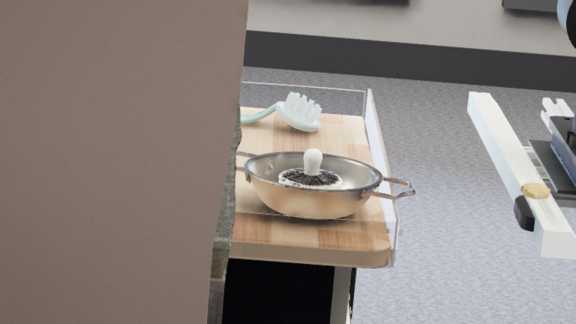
[INFO] the point at (x=537, y=322) depth from viewpoint: 9 ft
[INFO] measured depth of the point at (x=439, y=265): 10 ft
[INFO] the point at (x=412, y=245) z distance from camera: 10 ft
[INFO] measured depth of the point at (x=489, y=293): 10 ft
[INFO] range to the point at (x=509, y=319): 9 ft
[INFO] camera depth of the point at (x=281, y=117): 5 ft
[INFO] distance camera to the point at (x=357, y=294): 9 ft
